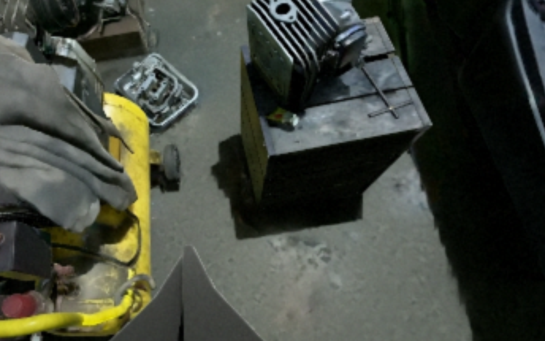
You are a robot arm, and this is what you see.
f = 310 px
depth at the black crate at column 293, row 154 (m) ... 0.60
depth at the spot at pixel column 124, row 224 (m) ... 0.57
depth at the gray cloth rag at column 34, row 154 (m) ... 0.33
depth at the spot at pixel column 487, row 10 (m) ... 0.75
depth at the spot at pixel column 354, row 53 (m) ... 0.58
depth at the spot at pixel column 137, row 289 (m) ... 0.54
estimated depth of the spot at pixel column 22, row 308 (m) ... 0.33
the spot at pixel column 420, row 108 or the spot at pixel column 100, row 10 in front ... spot at pixel column 420, row 108
